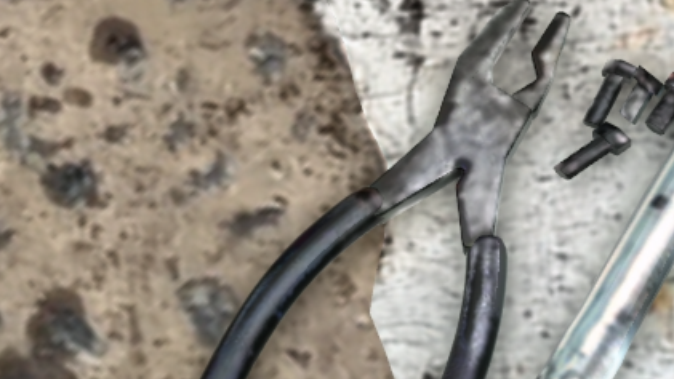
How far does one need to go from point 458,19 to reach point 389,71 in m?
0.03

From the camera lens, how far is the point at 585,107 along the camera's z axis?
2.292ft

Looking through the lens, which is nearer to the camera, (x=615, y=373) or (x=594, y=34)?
(x=615, y=373)

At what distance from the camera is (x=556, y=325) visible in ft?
2.22

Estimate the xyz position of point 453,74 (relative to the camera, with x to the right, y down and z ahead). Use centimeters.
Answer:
(3.2, -3.2, 69.5)

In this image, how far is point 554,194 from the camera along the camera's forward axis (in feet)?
2.26

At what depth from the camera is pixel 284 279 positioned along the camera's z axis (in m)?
0.68

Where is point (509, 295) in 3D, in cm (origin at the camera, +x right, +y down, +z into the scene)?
(4.6, 2.8, 68.0)

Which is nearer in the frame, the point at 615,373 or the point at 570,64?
the point at 615,373

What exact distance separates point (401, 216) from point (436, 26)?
58 millimetres

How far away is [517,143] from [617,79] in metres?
0.03

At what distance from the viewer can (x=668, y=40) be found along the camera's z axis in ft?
2.31

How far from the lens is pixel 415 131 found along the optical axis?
0.70m

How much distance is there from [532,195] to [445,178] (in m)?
0.03

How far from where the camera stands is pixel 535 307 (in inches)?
26.70

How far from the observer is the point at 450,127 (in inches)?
27.12

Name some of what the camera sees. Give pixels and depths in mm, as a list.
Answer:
- black handled pliers [482,127]: 688 mm
- small dark bolt [607,93]: 691 mm
